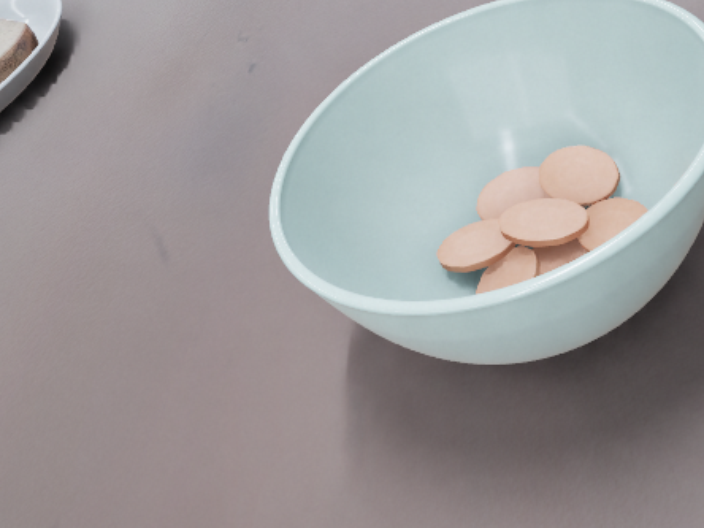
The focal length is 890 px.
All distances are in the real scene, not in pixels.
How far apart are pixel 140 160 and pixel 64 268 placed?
66 millimetres

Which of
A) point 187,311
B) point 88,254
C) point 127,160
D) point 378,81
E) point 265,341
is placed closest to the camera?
point 378,81

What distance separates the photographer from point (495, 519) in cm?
21.6

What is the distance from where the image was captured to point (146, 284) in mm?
349

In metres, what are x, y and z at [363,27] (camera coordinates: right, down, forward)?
(0.006, -0.111, 0.420)

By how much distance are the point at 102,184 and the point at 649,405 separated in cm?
28.4

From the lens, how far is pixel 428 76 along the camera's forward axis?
0.903 feet

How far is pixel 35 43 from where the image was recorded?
0.529 m

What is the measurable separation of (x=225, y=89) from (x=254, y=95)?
2.3 cm

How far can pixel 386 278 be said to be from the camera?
0.853ft

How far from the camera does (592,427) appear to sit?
0.222 m

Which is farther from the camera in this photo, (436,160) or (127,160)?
(127,160)

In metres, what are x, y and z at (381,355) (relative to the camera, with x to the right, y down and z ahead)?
(0.009, 0.028, 0.270)

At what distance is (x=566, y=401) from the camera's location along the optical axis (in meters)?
0.230

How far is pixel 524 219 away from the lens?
0.260 meters

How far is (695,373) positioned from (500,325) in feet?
0.208

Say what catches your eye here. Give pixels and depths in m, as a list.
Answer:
- carrot slice [568, 165]: 0.265 m
- green bowl [601, 67]: 0.257 m

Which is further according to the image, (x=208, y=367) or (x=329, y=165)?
(x=208, y=367)
